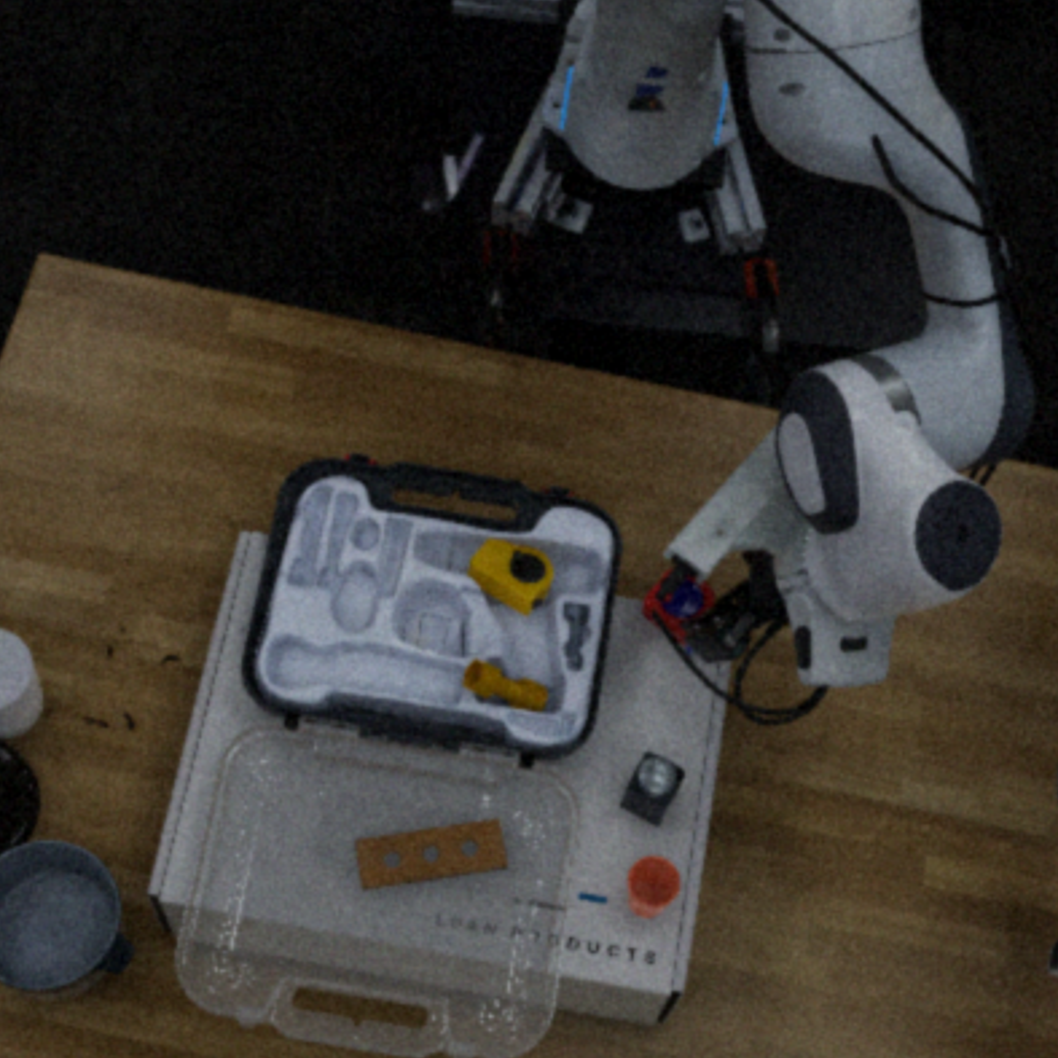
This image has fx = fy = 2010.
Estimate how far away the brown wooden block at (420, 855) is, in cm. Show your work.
Actual size: about 11.5 cm
Opposite edges: (357, 865), (504, 843)
Size in the image = sqrt((504 - 357)^2 + (865 - 843)^2) = 149 px
Distance = focal length * actual size / size in the image = 2010 * 11.5 / 149 = 155.1 cm
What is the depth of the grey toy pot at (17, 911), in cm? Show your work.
Actual size: about 12.9 cm
Opposite edges: (25, 843), (65, 998)
Size in the image = sqrt((65 - 25)^2 + (998 - 843)^2) = 160 px
Distance = focal length * actual size / size in the image = 2010 * 12.9 / 160 = 162.1 cm
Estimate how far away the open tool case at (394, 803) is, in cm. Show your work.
Actual size: about 48.8 cm
Opposite edges: (353, 1049), (451, 469)
Size in the image = sqrt((451 - 353)^2 + (1049 - 469)^2) = 588 px
Distance = focal length * actual size / size in the image = 2010 * 48.8 / 588 = 166.8 cm
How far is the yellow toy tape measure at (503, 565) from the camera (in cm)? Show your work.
Actual size: about 6.6 cm
Opposite edges: (478, 550), (547, 592)
Size in the image = sqrt((547 - 478)^2 + (592 - 550)^2) = 81 px
Distance = focal length * actual size / size in the image = 2010 * 6.6 / 81 = 163.8 cm
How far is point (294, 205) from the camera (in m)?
2.81
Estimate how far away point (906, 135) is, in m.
1.26
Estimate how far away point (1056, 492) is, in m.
1.86
